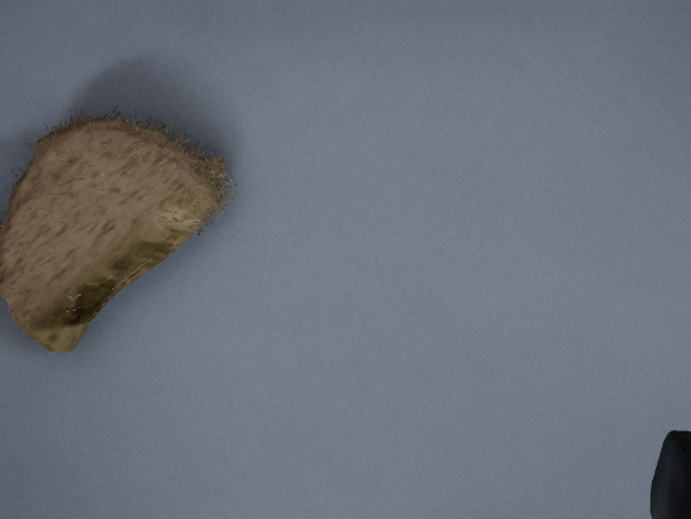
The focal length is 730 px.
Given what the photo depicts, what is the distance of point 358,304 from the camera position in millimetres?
292

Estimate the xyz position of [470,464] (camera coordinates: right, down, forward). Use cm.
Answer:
(5.1, 8.3, 29.6)

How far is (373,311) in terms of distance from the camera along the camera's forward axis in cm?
29.3

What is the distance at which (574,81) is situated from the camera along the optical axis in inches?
11.76

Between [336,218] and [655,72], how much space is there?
0.477 ft

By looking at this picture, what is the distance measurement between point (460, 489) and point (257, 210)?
0.140 meters

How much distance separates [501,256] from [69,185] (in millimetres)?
166

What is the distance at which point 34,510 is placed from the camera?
283 millimetres

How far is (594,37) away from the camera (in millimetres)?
299

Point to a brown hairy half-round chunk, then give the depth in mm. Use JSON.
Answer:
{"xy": [81, 204], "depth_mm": 251}

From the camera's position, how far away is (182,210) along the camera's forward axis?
25.9 cm

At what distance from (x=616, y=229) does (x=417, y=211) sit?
8.3 centimetres

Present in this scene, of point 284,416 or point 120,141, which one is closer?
point 120,141

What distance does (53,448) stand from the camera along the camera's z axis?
283 millimetres

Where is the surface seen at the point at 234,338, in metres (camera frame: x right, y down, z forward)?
(-0.044, 0.031, 0.288)

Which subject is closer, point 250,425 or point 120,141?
point 120,141

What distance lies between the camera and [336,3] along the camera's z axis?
0.955 ft

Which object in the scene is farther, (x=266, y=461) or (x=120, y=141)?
(x=266, y=461)
